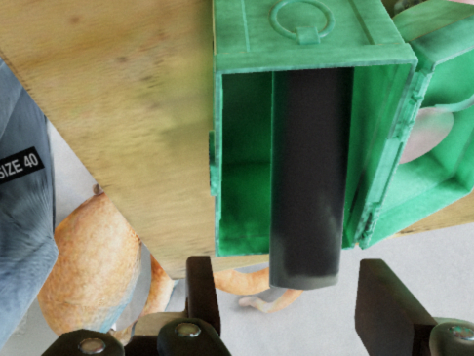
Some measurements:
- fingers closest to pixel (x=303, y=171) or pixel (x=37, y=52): Pixel (x=303, y=171).
